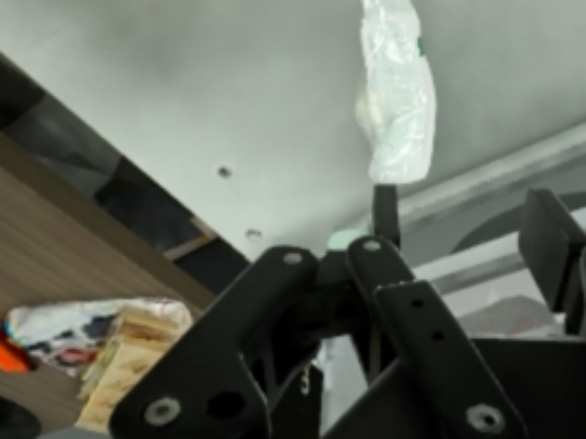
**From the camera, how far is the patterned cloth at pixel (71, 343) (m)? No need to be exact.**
about 0.60m

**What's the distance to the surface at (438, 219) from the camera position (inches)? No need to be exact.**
about 12in

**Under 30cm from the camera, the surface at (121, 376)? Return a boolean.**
false

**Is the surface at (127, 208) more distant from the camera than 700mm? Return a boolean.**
true

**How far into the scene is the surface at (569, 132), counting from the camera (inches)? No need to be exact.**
about 10in

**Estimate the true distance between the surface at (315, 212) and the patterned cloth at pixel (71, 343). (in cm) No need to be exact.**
about 40cm

